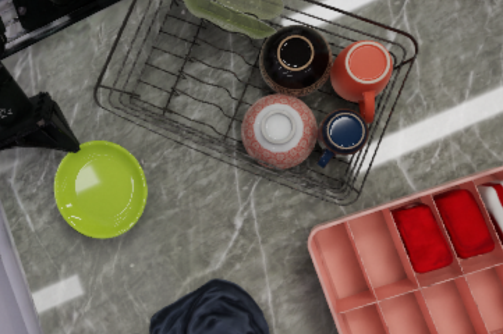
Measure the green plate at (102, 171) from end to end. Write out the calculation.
Real span ~ 15.1 cm
Endpoints: (101, 140), (101, 237)
Span in pixels = 237 - 140 = 97 px
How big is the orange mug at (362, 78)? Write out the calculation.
Real span ~ 8.0 cm
Endpoints: (331, 66), (384, 87)
Span in pixels = sqrt((384 - 331)**2 + (87 - 66)**2) = 57 px
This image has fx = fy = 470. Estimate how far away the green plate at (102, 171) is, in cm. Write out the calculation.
Depth = focal length * real span / span in pixels = 470 * 15.1 / 97 = 73.2 cm
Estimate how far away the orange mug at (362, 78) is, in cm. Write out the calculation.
Depth = focal length * real span / span in pixels = 470 * 8.0 / 57 = 66.0 cm
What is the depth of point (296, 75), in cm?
67.7
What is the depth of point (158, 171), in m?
0.77
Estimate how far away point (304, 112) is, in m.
0.69
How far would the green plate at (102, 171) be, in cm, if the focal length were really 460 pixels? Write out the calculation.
Depth = focal length * real span / span in pixels = 460 * 15.1 / 97 = 71.6 cm
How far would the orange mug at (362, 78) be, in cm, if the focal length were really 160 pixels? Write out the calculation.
Depth = focal length * real span / span in pixels = 160 * 8.0 / 57 = 22.5 cm
